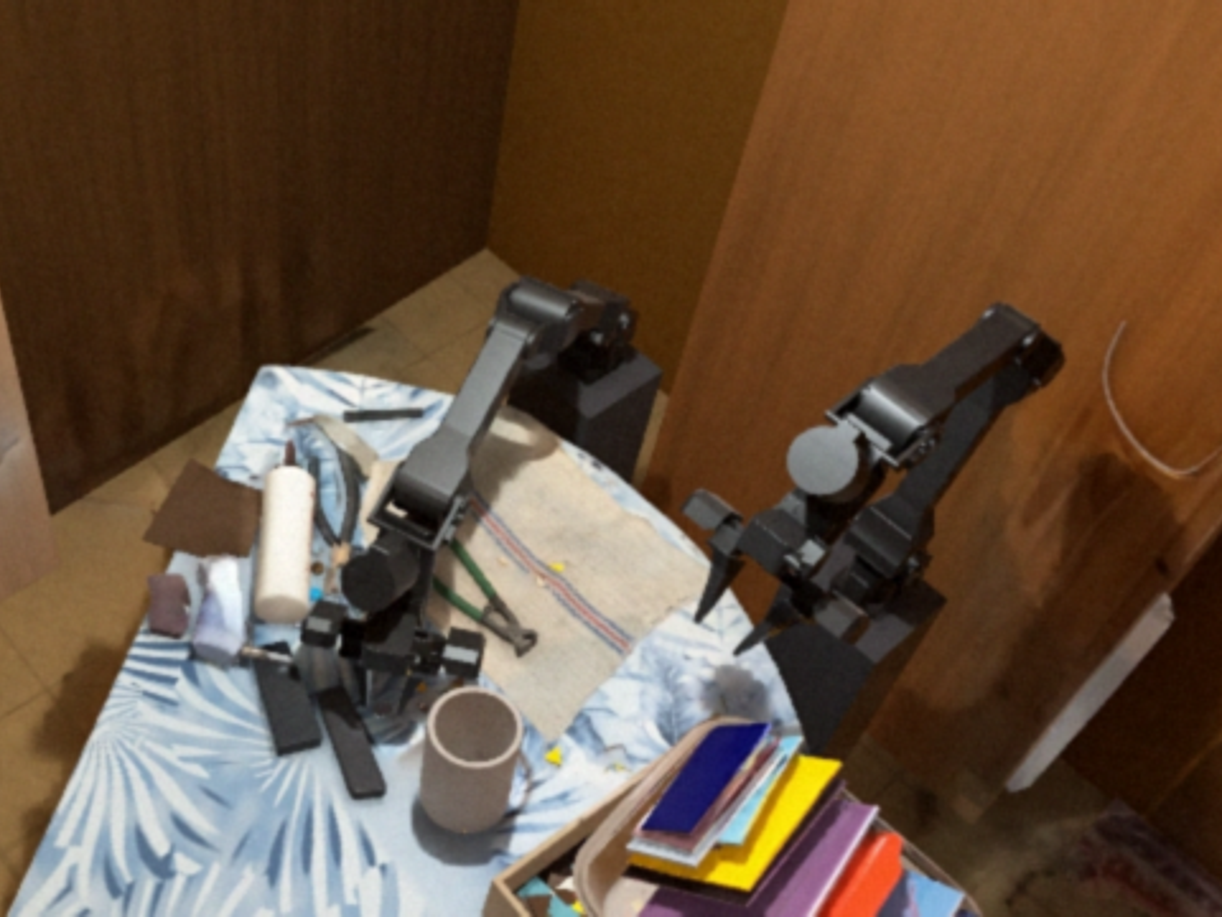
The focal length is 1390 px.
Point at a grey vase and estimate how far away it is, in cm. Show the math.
Location: (469, 722)
Opposite edges: (423, 750), (514, 768)
Size in pixels = sqrt((514 - 423)^2 + (768 - 750)^2) = 93 px
Real size ≈ 8.7 cm
Distance from the camera = focal length * real size / size in pixels = 1390 * 8.7 / 93 = 130.0 cm
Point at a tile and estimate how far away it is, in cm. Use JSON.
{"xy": [632, 846], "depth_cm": 127.3}
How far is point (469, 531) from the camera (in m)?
1.632
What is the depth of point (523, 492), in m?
1.674
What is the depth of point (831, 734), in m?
1.692
